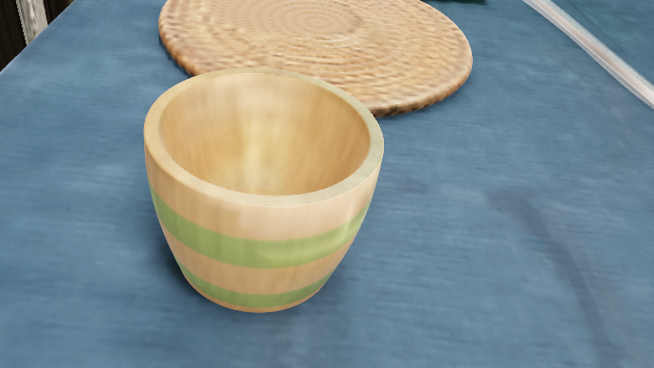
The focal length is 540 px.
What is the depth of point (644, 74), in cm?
28.3
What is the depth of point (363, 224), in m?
0.18
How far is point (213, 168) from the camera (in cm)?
15.8
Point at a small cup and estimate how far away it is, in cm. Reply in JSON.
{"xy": [225, 153], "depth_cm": 15.9}
